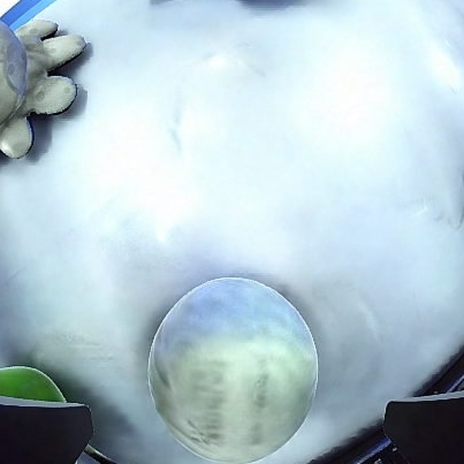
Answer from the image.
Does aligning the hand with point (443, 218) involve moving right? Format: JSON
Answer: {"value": true}
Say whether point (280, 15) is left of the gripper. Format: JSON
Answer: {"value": false}
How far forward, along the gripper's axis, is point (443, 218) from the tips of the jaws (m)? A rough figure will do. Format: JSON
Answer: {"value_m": 0.04}
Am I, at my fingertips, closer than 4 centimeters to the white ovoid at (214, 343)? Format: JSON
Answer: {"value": true}
